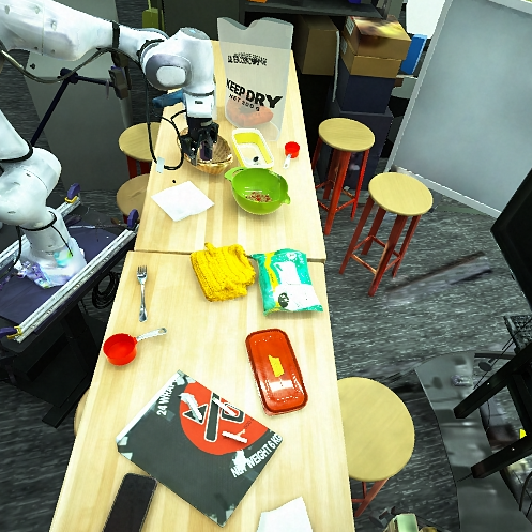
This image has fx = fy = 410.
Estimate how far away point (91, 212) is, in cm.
157.2
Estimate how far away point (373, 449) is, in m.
1.275
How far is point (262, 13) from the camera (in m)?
2.643
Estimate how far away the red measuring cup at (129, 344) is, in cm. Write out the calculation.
True size: about 15.2 cm
Edges: (106, 356), (164, 327)
Apparent size = sqrt((164 - 106)^2 + (356 - 327)^2) = 65 px
Distance from the camera = focal length * true size / apparent size = 410 * 15.2 / 65 = 95.9 cm
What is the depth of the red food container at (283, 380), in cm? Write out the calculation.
True size: about 12.2 cm
Edges: (253, 377), (298, 364)
Apparent size = sqrt((298 - 253)^2 + (377 - 364)^2) = 47 px
Distance from the camera = focal length * true size / apparent size = 410 * 12.2 / 47 = 106.4 cm
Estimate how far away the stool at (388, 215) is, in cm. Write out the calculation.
True size: about 55.4 cm
Edges: (363, 265), (409, 176)
Apparent size = sqrt((409 - 363)^2 + (265 - 176)^2) = 100 px
Distance from the camera = focal length * true size / apparent size = 410 * 55.4 / 100 = 227.1 cm
